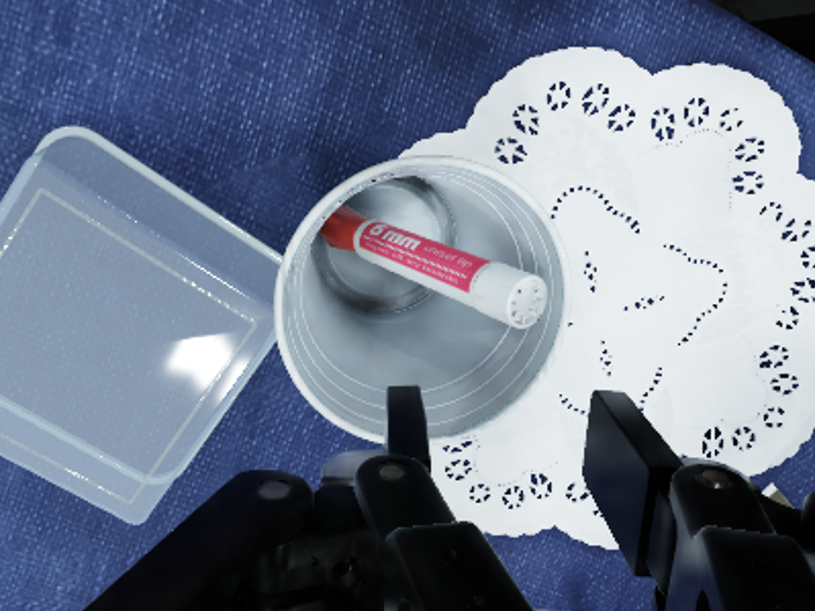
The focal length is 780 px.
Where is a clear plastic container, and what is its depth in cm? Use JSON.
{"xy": [74, 262], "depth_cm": 29.6}
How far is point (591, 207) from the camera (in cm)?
36.5
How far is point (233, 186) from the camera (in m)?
0.350
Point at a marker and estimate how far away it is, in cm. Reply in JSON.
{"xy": [515, 297], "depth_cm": 25.5}
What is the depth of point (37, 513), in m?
0.387
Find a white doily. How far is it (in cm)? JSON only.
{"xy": [693, 374], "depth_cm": 39.0}
